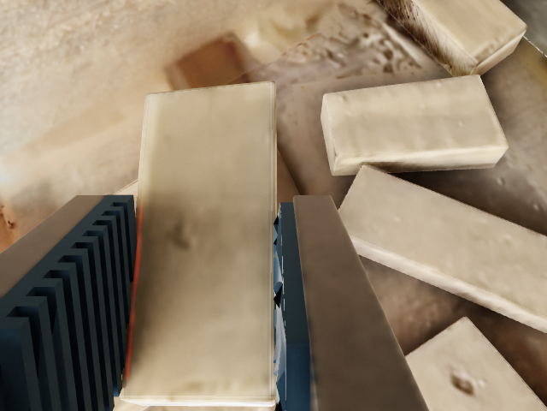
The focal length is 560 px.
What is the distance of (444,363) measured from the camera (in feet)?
0.441

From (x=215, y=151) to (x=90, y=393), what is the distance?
43 millimetres

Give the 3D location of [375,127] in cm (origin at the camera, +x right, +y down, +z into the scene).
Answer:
(2.9, -2.2, 15.7)

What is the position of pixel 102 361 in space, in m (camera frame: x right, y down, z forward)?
(-0.021, 0.020, 0.070)

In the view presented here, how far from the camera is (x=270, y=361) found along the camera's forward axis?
0.080m

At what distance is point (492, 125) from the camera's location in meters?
0.158

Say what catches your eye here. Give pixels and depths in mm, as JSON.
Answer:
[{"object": "long slat", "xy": [489, 274], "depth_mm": 144}]

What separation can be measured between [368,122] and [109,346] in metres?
0.105

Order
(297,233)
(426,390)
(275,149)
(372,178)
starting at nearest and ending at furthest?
(297,233) → (275,149) → (426,390) → (372,178)

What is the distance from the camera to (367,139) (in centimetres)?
15.6

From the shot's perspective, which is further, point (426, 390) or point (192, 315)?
point (426, 390)

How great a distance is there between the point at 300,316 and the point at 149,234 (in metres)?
0.043

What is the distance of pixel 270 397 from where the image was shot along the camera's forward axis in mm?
78

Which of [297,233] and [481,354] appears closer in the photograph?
[297,233]

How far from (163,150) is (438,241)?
0.084m

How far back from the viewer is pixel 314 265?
5.9 cm

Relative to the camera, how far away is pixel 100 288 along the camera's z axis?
0.225 feet

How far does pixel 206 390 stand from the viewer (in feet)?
0.257
